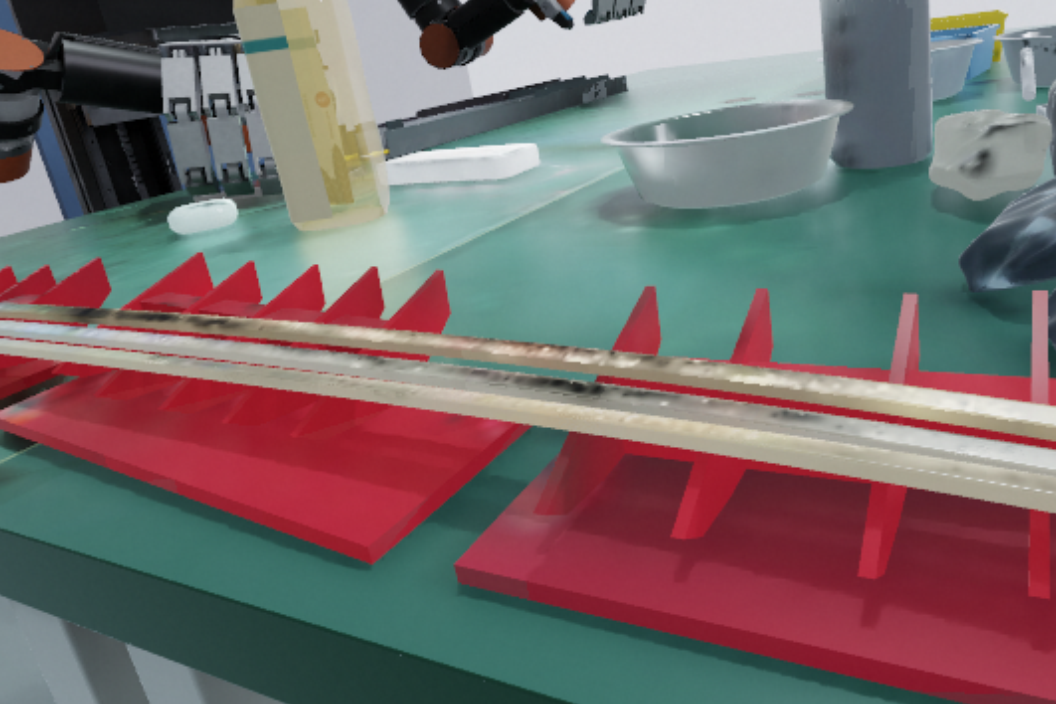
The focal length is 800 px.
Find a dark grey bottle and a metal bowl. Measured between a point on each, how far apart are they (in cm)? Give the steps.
Dark grey bottle: at (872, 32), depth ~ 50.6 cm
Metal bowl: at (720, 172), depth ~ 46.6 cm
Offset in the image plane ~ 13.7 cm
Depth offset = 50.6 - 46.6 = 4.0 cm
Straight-line distance = sqrt(offset in the image plane**2 + depth offset**2) = sqrt(13.7**2 + 4.0**2) = 14.3 cm
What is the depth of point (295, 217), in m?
0.59
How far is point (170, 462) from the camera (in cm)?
24.3
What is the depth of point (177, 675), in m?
0.28
